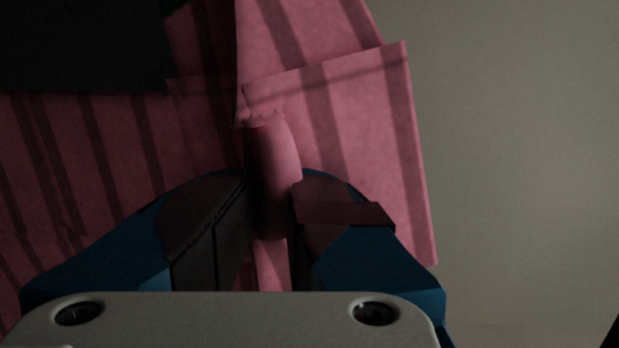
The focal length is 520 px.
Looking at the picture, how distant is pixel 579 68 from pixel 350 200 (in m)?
1.001

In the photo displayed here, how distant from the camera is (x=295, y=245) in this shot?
0.133 m

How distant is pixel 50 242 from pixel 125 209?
58 mm

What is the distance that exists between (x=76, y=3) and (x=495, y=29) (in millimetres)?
740

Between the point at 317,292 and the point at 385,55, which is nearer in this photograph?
the point at 317,292

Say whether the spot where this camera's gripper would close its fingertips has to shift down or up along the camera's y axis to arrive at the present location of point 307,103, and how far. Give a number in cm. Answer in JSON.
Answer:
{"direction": "up", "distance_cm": 3.2}

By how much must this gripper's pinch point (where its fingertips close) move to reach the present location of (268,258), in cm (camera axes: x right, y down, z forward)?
(-0.1, 2.2, 0.3)

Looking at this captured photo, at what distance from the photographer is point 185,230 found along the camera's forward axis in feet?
0.400

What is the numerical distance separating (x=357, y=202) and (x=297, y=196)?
0.018 metres

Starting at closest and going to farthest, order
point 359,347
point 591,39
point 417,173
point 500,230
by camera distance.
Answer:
point 359,347 → point 417,173 → point 591,39 → point 500,230

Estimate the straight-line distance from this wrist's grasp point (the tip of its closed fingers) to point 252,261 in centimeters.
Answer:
2.4

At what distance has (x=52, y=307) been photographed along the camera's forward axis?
87mm

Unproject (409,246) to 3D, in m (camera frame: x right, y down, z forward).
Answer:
(0.038, 0.028, 0.200)

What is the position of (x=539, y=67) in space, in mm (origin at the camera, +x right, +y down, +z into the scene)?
(444, -206, 1008)

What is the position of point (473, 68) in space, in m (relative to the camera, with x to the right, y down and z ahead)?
(0.329, -0.211, 1.049)

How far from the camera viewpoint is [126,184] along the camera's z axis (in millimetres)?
233

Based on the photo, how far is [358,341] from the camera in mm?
79

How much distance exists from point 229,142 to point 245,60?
1.82 inches

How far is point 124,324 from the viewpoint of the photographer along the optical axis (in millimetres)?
83

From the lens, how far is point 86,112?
0.220m

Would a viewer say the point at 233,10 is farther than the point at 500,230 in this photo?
No

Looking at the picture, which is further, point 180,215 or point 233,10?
point 233,10

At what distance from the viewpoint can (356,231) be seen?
0.403ft

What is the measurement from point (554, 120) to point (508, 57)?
157 mm

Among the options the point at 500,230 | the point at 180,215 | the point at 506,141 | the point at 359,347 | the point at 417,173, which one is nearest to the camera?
the point at 359,347

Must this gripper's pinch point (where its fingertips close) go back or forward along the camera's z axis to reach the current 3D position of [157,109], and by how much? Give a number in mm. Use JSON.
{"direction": "forward", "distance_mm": 24}

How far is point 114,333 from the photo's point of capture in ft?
0.265
